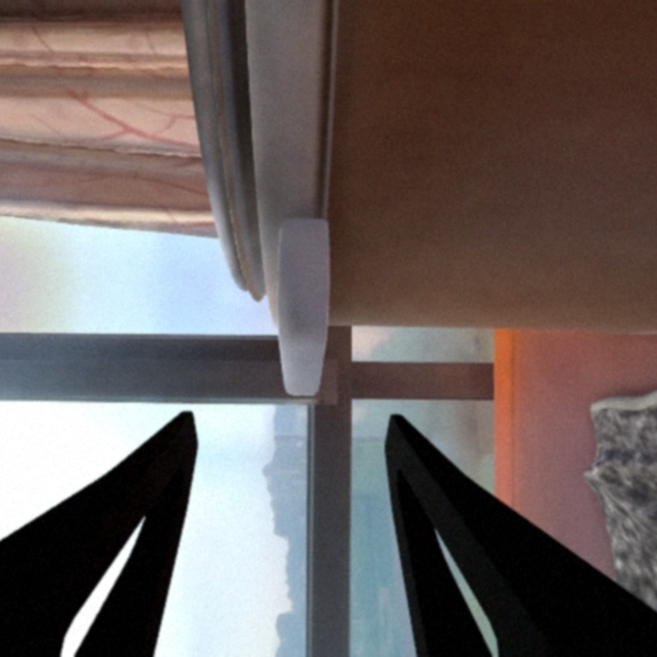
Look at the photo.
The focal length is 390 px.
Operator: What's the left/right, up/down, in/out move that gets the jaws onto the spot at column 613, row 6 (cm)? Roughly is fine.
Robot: right by 7 cm; up by 10 cm; forward by 3 cm
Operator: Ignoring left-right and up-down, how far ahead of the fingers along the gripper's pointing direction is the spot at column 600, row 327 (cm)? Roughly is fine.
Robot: ~8 cm
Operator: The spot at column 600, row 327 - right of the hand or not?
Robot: yes
